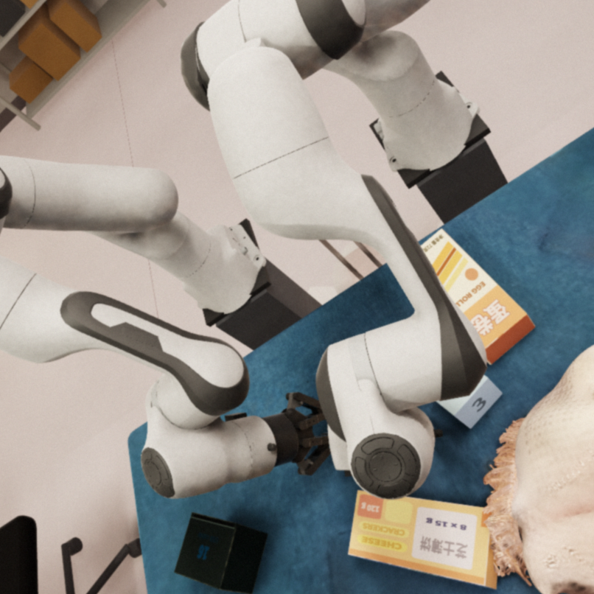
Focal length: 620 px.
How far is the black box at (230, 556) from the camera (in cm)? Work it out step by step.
Real span ≈ 13.2 cm
Endpoints: (182, 543), (259, 565)
Apparent span = sqrt((259 - 182)^2 + (565 - 543)^2) = 80 px
Distance from the camera = focal length * real span / apparent span = 620 * 13.2 / 80 = 102.3 cm
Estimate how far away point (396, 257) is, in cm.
62.4
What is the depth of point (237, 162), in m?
0.615
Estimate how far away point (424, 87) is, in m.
1.022
